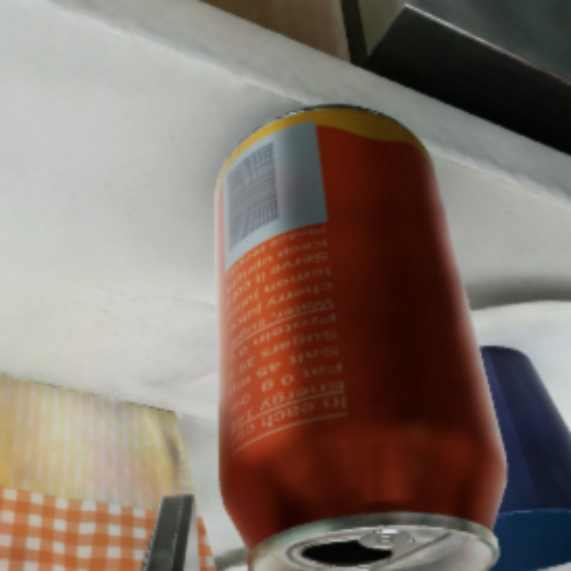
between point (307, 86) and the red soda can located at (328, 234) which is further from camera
Point (307, 86) sits farther back.

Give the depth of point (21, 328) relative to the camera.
Roughly 29.4 centimetres.

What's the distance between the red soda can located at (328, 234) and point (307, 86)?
It's about 6.1 centimetres.

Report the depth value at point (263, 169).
Depth: 19.9 centimetres.

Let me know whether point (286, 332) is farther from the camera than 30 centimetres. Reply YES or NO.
NO

